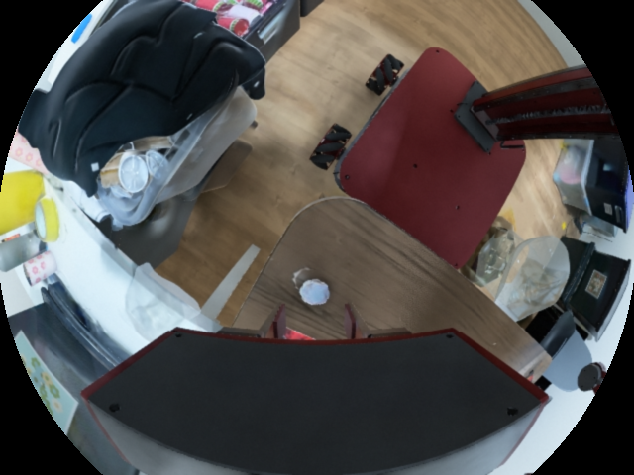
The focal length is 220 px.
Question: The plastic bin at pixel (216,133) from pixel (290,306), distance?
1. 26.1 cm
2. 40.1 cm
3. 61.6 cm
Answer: 2

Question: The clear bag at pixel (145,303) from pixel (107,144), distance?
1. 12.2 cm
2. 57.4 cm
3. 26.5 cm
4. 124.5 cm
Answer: 3

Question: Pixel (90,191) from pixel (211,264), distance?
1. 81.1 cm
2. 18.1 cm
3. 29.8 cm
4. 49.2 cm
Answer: 1

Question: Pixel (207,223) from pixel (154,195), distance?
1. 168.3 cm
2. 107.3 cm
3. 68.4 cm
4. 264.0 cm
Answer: 3

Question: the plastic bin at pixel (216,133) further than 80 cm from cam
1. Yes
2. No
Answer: 2

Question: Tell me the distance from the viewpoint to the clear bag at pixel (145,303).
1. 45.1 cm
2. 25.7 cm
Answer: 2

